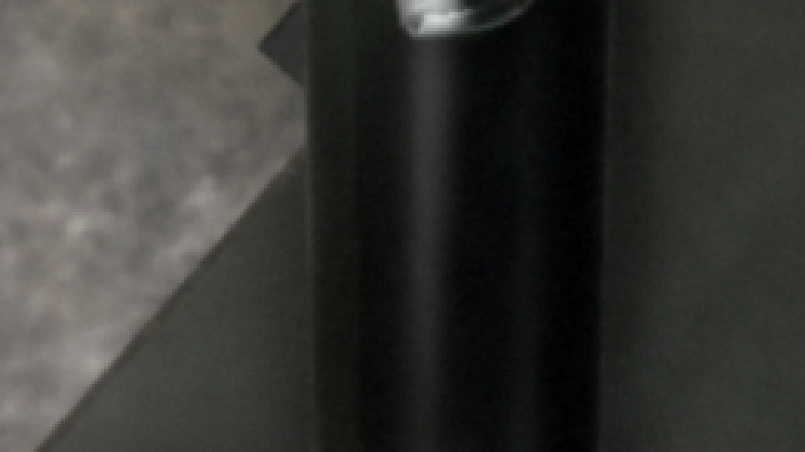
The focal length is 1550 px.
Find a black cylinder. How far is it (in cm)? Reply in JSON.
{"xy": [422, 23], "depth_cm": 16.4}
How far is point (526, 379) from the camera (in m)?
0.191
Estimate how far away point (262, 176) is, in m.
1.174
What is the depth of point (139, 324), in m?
1.184
